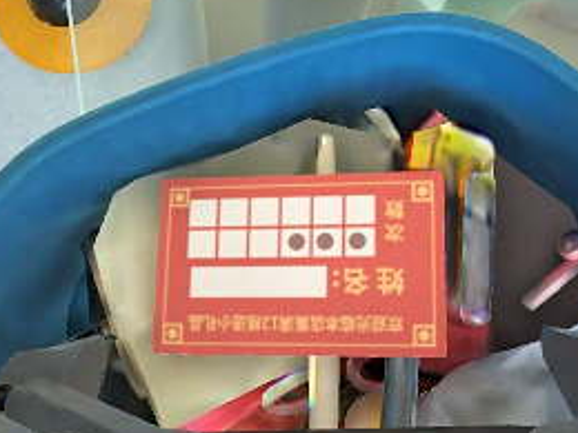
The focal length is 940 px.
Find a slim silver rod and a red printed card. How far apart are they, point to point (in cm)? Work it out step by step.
Slim silver rod: at (405, 416), depth ≈ 26.8 cm
Red printed card: at (252, 280), depth ≈ 28.6 cm
Offset in the image plane ≈ 5.7 cm
Depth offset = 28.6 - 26.8 = 1.8 cm
Distance = sqrt(offset in the image plane^2 + depth offset^2) = sqrt(5.7^2 + 1.8^2) = 6.0 cm
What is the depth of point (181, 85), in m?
0.271
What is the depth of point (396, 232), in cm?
28.0
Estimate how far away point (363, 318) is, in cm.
27.6
